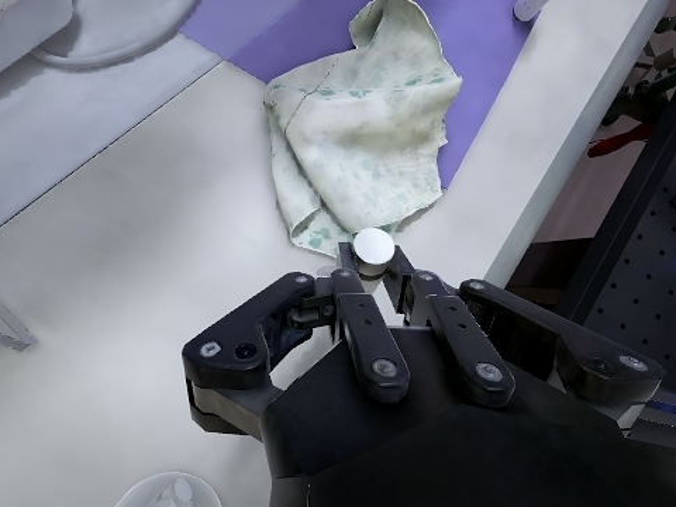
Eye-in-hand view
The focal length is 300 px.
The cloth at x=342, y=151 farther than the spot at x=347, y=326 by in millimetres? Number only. 205
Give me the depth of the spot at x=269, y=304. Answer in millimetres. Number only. 103
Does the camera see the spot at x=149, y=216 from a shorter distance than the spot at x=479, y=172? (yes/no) Yes.
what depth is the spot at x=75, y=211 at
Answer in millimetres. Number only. 262
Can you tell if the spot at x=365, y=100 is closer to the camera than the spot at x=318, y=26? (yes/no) Yes.
